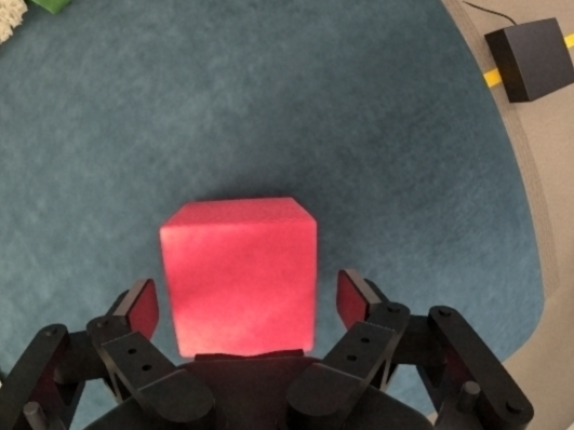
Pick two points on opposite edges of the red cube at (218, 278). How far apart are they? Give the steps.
Real span ≈ 7.0 cm
Edges: (166, 281), (316, 274)
Span in the image = sqrt((316 - 166)^2 + (281 - 274)^2) = 150 px
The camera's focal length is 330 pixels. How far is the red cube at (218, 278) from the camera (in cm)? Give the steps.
Distance from the camera = focal length * real span / span in the image = 330 * 7.0 / 150 = 15.4 cm
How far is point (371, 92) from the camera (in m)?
0.18
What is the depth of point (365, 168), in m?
0.20
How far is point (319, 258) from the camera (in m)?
0.22
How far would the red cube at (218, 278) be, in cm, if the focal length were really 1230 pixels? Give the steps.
Distance from the camera = focal length * real span / span in the image = 1230 * 7.0 / 150 = 57.4 cm
